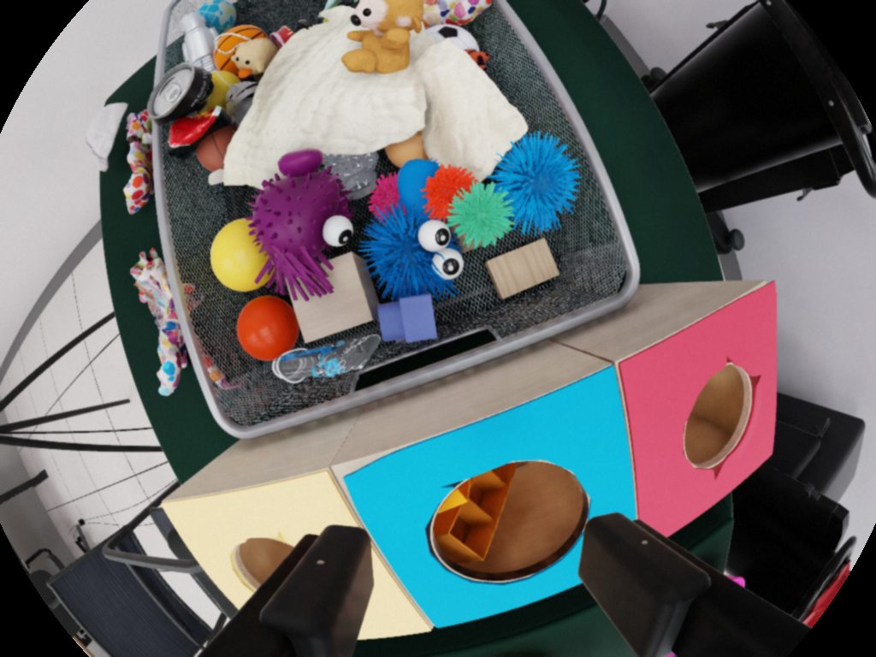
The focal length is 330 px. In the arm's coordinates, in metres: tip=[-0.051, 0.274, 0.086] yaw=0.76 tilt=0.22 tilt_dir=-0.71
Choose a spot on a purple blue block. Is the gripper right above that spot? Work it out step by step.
Purple blue block: pixel (418, 327)
Going straight down, the gripper lands at: (456, 438)
Offset right in the image ≈ -0.019 m
Offset up in the image ≈ 0.037 m
Image right, in the arm's axes = (cos(yaw), sin(yaw)) = (cos(0.76), sin(0.76)) = (0.725, 0.689)
Image up, in the arm's axes = (-sin(yaw), cos(yaw)) = (-0.689, 0.725)
Move = offset right × image right + offset up × image up = -0.019 × (0.725, 0.689) + 0.037 × (-0.689, 0.725) = (-0.039, 0.014) m
Goal = tip + move = (-0.051, 0.274) + (-0.039, 0.014) = (-0.090, 0.288) m
Distance to move = √((-0.039)² + 0.014²) = 0.041 m
Lined up (within 0.02 m)? 0.041 ≥ 0.02, so no
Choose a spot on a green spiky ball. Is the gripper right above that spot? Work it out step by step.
Green spiky ball: pixel (483, 220)
Going straight down, the gripper lands at: (456, 438)
Offset right in the image ≈ 0.021 m
Offset up in the image ≈ 0.103 m
Image right, in the arm's axes = (cos(yaw), sin(yaw)) = (cos(0.76), sin(0.76)) = (0.725, 0.689)
Image up, in the arm's axes = (-sin(yaw), cos(yaw)) = (-0.689, 0.725)
Move = offset right × image right + offset up × image up = 0.021 × (0.725, 0.689) + 0.103 × (-0.689, 0.725) = (-0.056, 0.089) m
Goal = tip + move = (-0.051, 0.274) + (-0.056, 0.089) = (-0.107, 0.363) m
Distance to move = √((-0.056)² + 0.089²) = 0.105 m
Lined up (within 0.02 m)? 0.105 ≥ 0.02, so no
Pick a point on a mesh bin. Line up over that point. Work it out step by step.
Mesh bin: pixel (399, 385)
Going straight down, the gripper lands at: (456, 438)
Offset right in the image ≈ -0.030 m
Offset up in the image ≈ 0.003 m
Image right, in the arm's axes = (cos(yaw), sin(yaw)) = (cos(0.76), sin(0.76)) = (0.725, 0.689)
Image up, in the arm's axes = (-sin(yaw), cos(yaw)) = (-0.689, 0.725)
Move = offset right × image right + offset up × image up = -0.030 × (0.725, 0.689) + 0.003 × (-0.689, 0.725) = (-0.024, -0.018) m
Goal = tip + move = (-0.051, 0.274) + (-0.024, -0.018) = (-0.075, 0.256) m
Distance to move = √((-0.024)² + (-0.018)²) = 0.030 m
Lined up before the move (within 0.02 m)? 0.030 ≥ 0.02, so no
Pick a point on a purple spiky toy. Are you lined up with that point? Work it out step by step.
Purple spiky toy: pixel (292, 233)
Going straight down, the gripper lands at: (456, 438)
Offset right in the image ≈ -0.098 m
Offset up in the image ≈ 0.097 m
Image right, in the arm's axes = (cos(yaw), sin(yaw)) = (cos(0.76), sin(0.76)) = (0.725, 0.689)
Image up, in the arm's axes = (-sin(yaw), cos(yaw)) = (-0.689, 0.725)
Move = offset right × image right + offset up × image up = -0.098 × (0.725, 0.689) + 0.097 × (-0.689, 0.725) = (-0.138, 0.003) m
Goal = tip + move = (-0.051, 0.274) + (-0.138, 0.003) = (-0.189, 0.277) m
Distance to move = √((-0.138)² + 0.003²) = 0.138 m
Lined up (within 0.02 m)? 0.138 ≥ 0.02, so no
